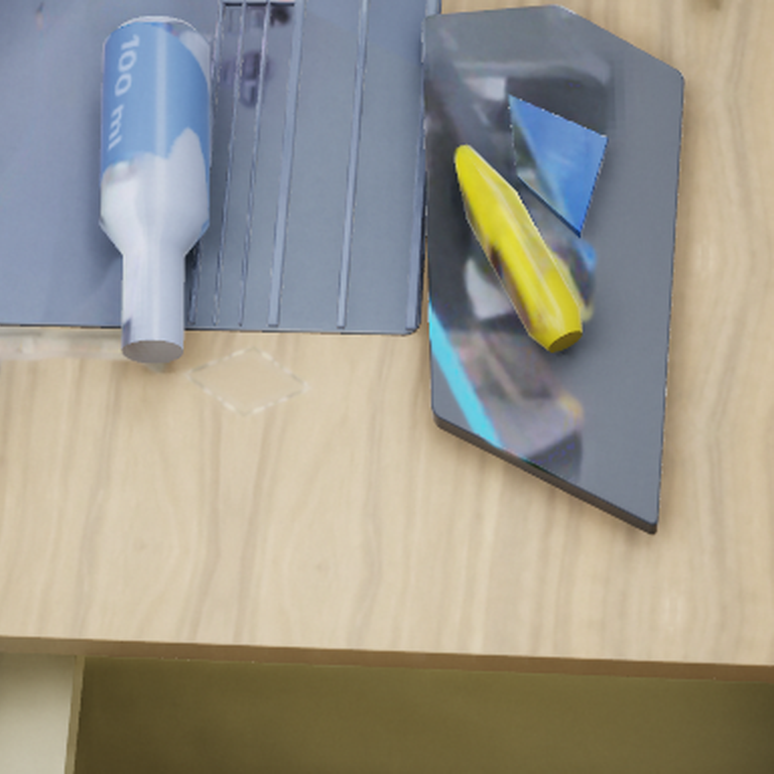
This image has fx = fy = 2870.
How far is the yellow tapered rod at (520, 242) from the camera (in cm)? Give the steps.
Actual size ≈ 1.8 cm
Edges: (490, 260), (538, 233)
Apparent size = √((538 − 490)² + (260 − 233)²) = 55 px
Distance from the camera = focal length × actual size / apparent size = 2870 × 1.8 / 55 = 93.9 cm
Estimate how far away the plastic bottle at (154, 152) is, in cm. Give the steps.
Actual size ≈ 11.6 cm
Edges: (154, 16), (154, 362)
Apparent size = 362 − 16 = 346 px
Distance from the camera = focal length × actual size / apparent size = 2870 × 11.6 / 346 = 96.2 cm
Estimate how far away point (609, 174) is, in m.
0.93
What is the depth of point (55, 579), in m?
0.92
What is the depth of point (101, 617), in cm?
90.8
